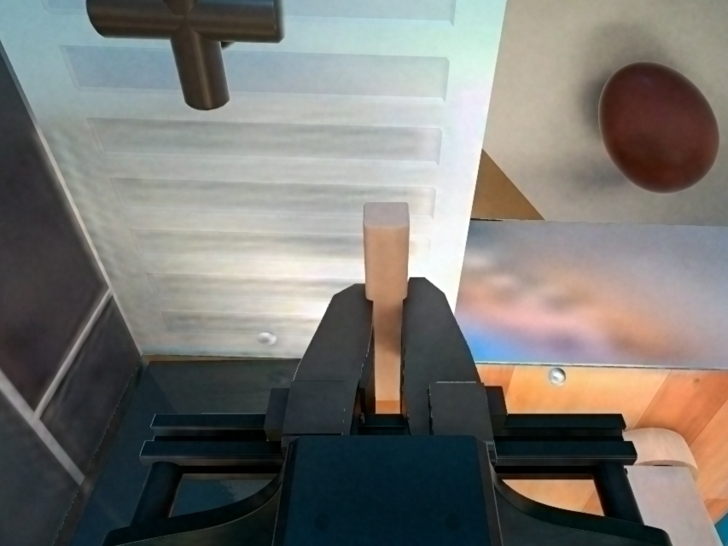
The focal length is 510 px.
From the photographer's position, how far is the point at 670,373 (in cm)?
19.3

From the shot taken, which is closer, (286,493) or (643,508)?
(286,493)

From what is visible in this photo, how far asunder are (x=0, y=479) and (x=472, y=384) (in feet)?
0.377

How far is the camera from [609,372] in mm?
195

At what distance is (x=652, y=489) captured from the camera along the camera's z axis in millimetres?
201

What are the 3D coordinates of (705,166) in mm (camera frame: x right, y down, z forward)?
(133, -41, 194)

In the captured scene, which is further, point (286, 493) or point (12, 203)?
point (12, 203)

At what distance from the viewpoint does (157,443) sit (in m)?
0.106

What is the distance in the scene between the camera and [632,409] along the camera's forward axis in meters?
0.210

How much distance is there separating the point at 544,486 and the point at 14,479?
0.226m

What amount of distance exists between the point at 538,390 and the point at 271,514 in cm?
15.0

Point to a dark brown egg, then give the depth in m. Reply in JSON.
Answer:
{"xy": [658, 153], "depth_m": 0.190}

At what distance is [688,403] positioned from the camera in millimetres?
206

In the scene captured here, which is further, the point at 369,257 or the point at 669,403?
the point at 669,403

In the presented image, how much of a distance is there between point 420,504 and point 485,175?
0.202m

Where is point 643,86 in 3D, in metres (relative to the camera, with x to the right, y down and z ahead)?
(0.102, -0.068, 0.184)

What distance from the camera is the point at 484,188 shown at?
0.249 m

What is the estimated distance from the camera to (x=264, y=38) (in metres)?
0.095
